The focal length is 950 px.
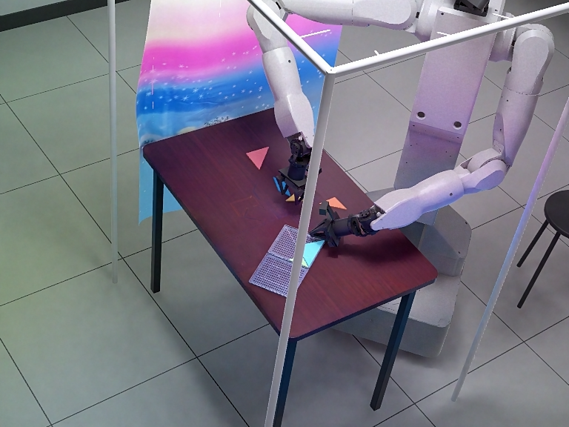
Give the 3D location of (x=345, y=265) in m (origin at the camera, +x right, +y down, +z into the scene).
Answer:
(0.197, 0.168, 3.052)

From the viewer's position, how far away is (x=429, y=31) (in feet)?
9.53

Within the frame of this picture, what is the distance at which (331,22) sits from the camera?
9.835ft

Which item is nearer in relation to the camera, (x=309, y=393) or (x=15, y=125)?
(x=309, y=393)

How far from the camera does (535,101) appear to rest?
116.54 inches

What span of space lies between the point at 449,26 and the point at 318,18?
42.6 centimetres

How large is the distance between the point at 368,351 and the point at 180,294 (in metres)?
0.80

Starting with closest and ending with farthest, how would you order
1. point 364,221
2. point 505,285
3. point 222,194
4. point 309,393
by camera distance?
point 364,221 < point 222,194 < point 309,393 < point 505,285

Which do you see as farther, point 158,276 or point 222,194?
point 158,276

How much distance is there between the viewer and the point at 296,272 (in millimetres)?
2441

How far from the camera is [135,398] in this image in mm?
3475

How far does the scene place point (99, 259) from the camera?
395.4cm

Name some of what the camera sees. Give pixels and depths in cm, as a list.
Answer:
- large light blue triangle [310,250]: 307.8 cm
- large pink triangle [258,153]: 340.6 cm
- perforated tray [278,256]: 304.2 cm

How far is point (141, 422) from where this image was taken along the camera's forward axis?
340.2 cm

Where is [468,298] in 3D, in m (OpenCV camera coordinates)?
(0.783, 0.361, 4.032)

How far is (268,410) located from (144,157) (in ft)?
3.40

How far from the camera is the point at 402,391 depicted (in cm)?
363.8

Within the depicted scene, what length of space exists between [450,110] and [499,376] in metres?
1.26
